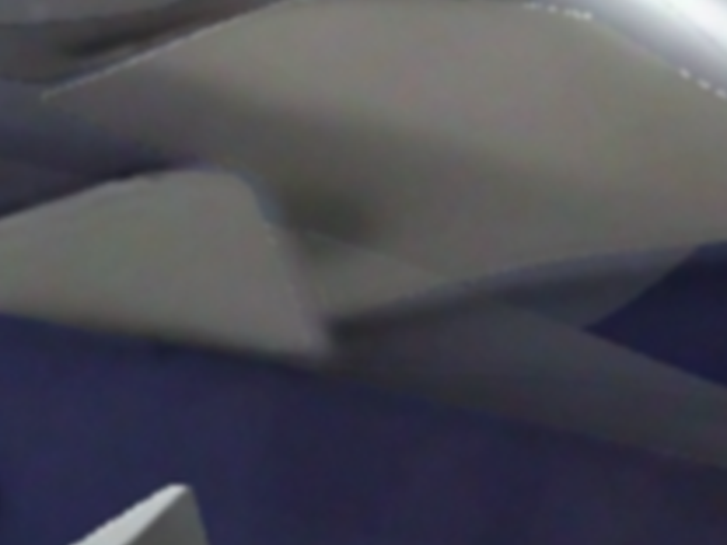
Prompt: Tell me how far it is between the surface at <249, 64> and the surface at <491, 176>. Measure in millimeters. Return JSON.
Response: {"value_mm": 66}

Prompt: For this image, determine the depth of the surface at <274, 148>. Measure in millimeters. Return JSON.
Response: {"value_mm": 233}

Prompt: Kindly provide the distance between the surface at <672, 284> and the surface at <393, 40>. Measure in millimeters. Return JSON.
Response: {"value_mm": 98}

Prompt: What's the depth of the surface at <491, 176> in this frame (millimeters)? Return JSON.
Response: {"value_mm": 232}

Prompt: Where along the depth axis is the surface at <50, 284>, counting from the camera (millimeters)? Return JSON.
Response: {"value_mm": 231}

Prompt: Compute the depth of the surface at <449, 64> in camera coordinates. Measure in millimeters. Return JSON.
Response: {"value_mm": 241}

